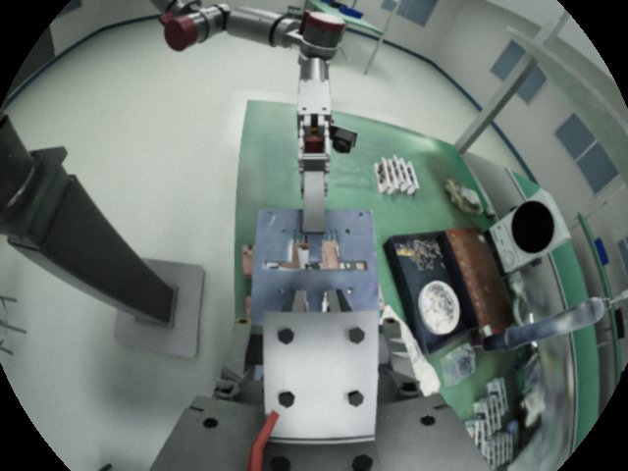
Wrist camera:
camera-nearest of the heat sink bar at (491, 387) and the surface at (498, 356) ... the heat sink bar at (491, 387)
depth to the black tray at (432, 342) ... 35.6 centimetres
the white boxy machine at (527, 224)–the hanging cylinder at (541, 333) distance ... 29.5 centimetres
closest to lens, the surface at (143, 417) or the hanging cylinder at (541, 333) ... the hanging cylinder at (541, 333)
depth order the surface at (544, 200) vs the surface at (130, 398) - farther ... the surface at (130, 398)
